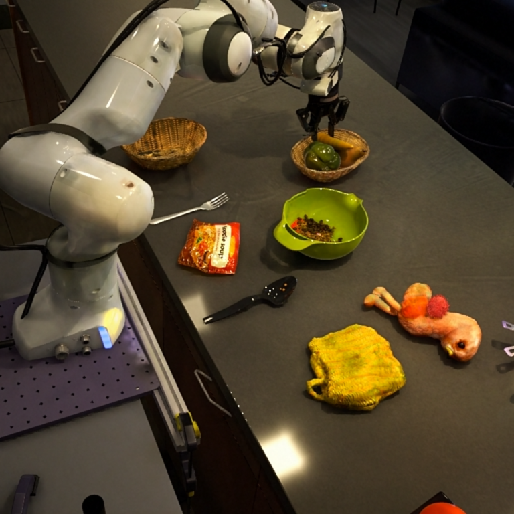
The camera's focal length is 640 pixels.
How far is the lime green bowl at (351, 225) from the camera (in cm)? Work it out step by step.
Actual span: about 18.9 cm
Edge pixels: (283, 208), (363, 236)
Span in pixels = sqrt((363 - 283)^2 + (236 - 208)^2) = 85 px
Distance = focal length * actual span / span in pixels = 640 * 18.9 / 85 = 142.3 cm
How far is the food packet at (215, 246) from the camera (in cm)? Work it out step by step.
Actual span: about 11.6 cm
Edge pixels: (185, 244), (238, 249)
Span in pixels = sqrt((238 - 185)^2 + (249 - 244)^2) = 53 px
Distance = focal length * actual span / span in pixels = 640 * 11.6 / 53 = 140.1 cm
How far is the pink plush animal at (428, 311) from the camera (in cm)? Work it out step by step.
Actual span: about 9.5 cm
Edge pixels: (414, 335), (439, 295)
Span in pixels = sqrt((439 - 414)^2 + (335 - 295)^2) = 47 px
Distance = focal length * actual span / span in pixels = 640 * 9.5 / 47 = 129.4 cm
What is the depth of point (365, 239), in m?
1.483
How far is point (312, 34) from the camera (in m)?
1.358
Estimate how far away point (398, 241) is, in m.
1.488
